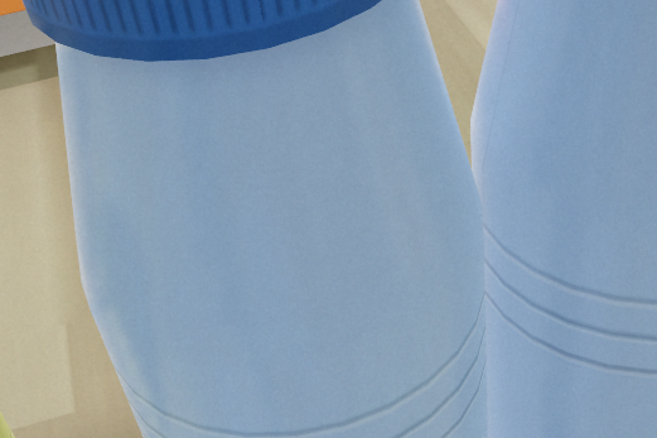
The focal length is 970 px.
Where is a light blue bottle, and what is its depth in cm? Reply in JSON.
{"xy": [285, 405], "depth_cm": 14.0}
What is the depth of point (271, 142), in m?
0.118
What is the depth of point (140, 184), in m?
0.124
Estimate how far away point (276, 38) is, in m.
0.108
